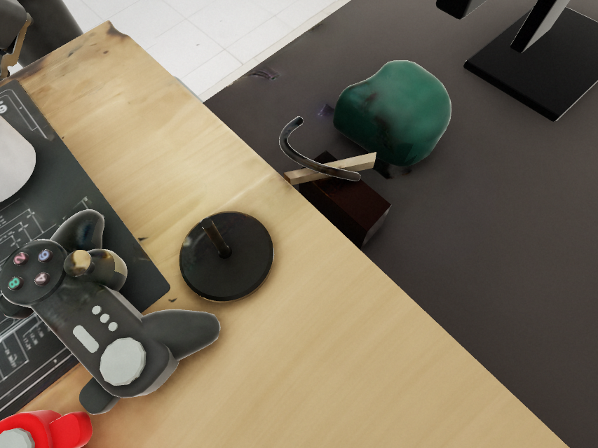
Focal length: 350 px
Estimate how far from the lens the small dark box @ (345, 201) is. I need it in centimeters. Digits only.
35.8
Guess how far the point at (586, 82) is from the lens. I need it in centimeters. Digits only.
46.9
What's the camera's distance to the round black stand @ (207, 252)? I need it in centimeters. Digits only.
29.0
